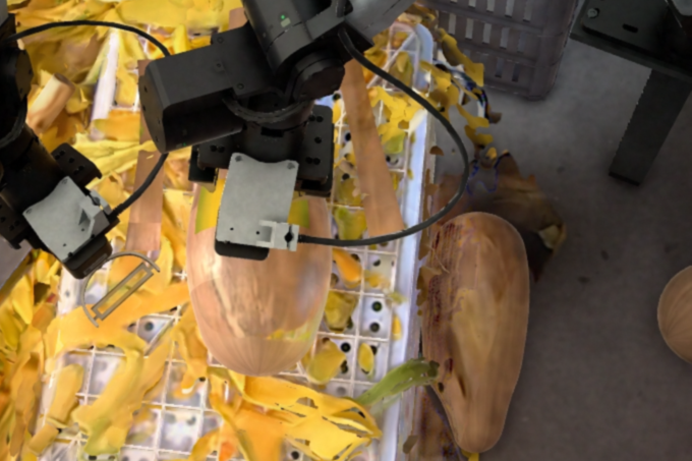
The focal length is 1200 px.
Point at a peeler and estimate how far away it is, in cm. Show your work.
Pixel: (141, 256)
Edge pixels: (83, 309), (144, 255)
Apparent size = sqrt((144 - 83)^2 + (309 - 255)^2) = 81 px
True size: about 7.7 cm
Depth = focal length * true size / apparent size = 1200 * 7.7 / 81 = 114.1 cm
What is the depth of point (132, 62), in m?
1.26
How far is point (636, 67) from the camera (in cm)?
149.4
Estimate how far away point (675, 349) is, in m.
1.31
